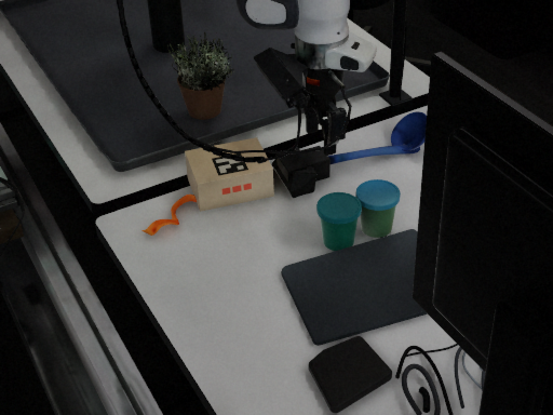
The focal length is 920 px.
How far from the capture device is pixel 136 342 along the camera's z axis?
240.2 centimetres

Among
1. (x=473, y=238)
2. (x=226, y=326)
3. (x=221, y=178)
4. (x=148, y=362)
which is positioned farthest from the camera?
(x=148, y=362)

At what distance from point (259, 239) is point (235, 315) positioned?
0.181m

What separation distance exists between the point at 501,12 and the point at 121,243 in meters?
2.276

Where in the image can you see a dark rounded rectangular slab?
[313,284]

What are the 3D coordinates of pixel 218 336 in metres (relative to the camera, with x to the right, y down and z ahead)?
(-0.086, 0.192, 1.374)

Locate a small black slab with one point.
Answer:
(362, 366)

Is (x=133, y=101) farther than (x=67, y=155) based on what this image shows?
Yes

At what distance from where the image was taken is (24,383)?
2304mm

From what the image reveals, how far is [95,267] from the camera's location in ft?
8.655

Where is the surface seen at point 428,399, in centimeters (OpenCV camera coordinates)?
(20.5, 25.9, 124.6)

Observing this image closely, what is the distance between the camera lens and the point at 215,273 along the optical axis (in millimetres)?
1483

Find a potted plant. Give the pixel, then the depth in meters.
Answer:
[208,89], 1.769 meters

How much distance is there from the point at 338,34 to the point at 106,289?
1.331m

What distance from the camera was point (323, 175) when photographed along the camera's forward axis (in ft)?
5.467

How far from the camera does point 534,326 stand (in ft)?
2.639

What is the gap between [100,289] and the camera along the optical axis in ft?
8.418

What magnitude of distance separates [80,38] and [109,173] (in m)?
0.548

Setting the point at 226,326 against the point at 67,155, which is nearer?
the point at 226,326

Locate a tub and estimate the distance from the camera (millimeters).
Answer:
(369, 218), 1513 millimeters

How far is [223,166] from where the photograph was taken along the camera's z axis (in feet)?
5.280
